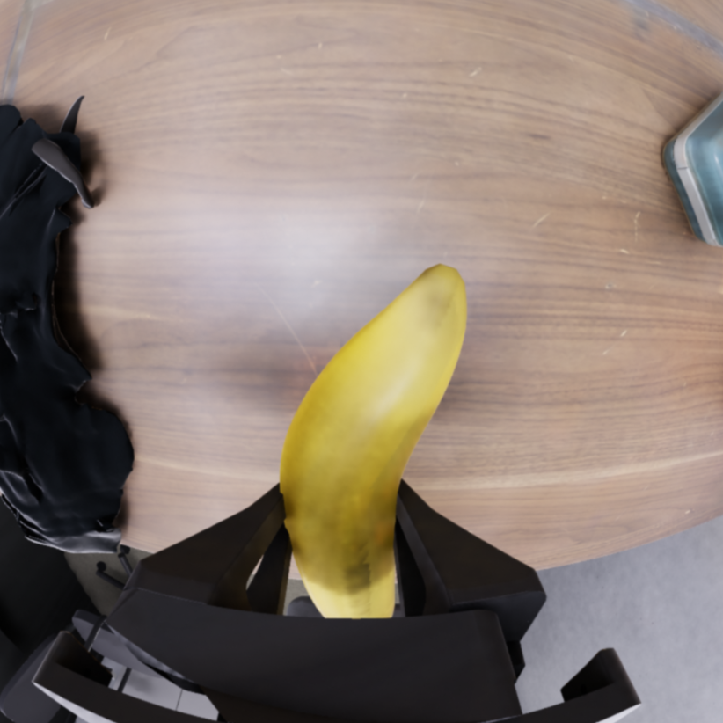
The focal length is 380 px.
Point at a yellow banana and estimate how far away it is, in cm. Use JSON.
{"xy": [363, 394], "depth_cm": 9.1}
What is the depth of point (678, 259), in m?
0.187
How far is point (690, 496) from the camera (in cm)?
25.0
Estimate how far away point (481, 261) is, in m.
0.190
